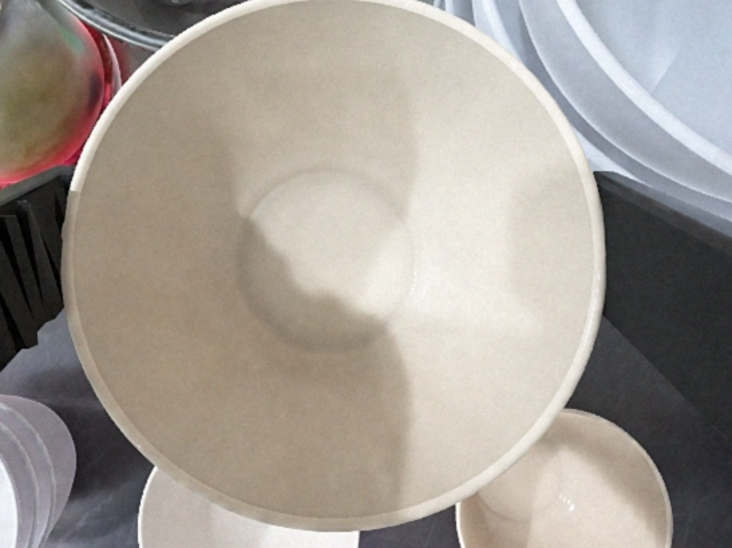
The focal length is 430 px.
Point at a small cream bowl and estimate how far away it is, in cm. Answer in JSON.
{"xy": [403, 338], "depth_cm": 11.0}
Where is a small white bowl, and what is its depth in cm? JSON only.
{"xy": [51, 427], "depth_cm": 21.1}
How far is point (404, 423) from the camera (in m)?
0.089
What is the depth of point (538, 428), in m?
0.069
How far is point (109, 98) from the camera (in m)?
0.255
